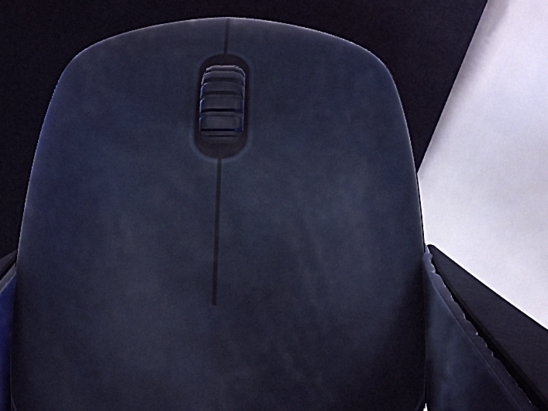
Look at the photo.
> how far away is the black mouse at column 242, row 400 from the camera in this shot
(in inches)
3.7 inches
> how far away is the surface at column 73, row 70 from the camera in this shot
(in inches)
4.8 inches
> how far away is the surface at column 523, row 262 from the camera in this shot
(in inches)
8.5 inches
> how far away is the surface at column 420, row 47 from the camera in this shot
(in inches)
9.0 inches
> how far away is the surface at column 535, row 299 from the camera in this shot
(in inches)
8.4 inches
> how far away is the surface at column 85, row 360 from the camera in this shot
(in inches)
3.8 inches
